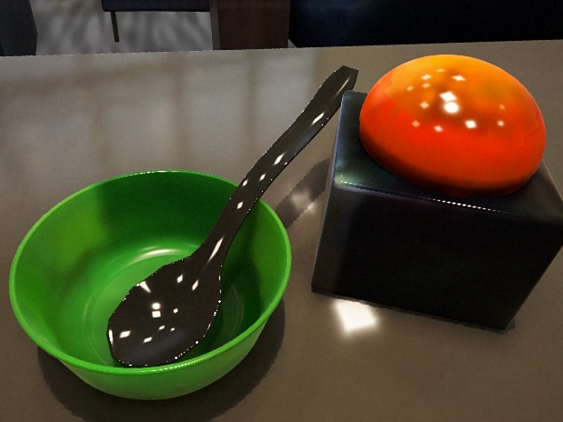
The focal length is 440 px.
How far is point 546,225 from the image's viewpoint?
189mm

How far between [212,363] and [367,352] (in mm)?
88

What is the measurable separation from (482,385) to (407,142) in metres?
0.121

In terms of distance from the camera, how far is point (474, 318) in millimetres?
233

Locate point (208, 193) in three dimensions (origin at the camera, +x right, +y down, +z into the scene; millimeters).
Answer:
(-40, -10, 243)

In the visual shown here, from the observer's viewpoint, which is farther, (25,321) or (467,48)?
(467,48)

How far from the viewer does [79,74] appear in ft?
1.388

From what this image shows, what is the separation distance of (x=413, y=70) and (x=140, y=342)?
0.176 m

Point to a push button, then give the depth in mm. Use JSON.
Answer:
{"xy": [457, 127], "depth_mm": 183}

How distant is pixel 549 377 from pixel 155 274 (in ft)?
0.652

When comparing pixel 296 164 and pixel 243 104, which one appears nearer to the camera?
pixel 296 164

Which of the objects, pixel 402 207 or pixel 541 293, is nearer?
pixel 402 207

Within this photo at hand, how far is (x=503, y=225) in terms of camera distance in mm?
192

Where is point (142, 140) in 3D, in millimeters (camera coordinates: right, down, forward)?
(-110, -56, 346)

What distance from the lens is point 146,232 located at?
252 millimetres

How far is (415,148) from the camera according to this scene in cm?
19.0

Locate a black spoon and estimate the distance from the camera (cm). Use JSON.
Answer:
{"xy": [176, 326], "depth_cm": 20.8}

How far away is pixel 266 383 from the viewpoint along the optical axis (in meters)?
0.205

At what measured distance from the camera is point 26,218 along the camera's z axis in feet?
0.889
